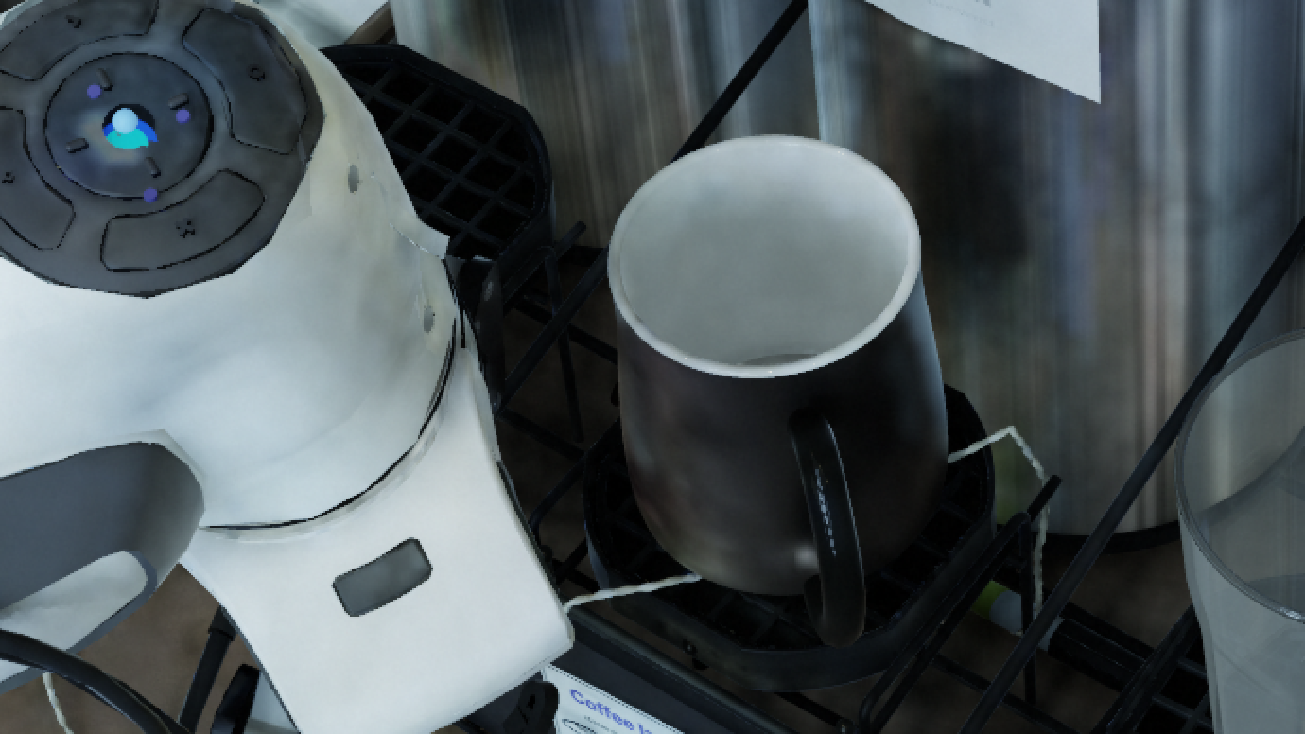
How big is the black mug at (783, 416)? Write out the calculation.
Real size ≈ 12.3 cm
Edges: (755, 136), (801, 593)
Size in the image = √((801 - 755)² + (593 - 136)²) = 459 px
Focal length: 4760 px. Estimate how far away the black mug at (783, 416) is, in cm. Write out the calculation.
Depth = focal length · real size / size in the image = 4760 · 12.3 / 459 = 127.6 cm
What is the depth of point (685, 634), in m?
1.29
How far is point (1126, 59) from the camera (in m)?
1.23
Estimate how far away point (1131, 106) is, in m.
1.24
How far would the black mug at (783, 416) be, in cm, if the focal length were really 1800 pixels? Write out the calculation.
Depth = focal length · real size / size in the image = 1800 · 12.3 / 459 = 48.2 cm
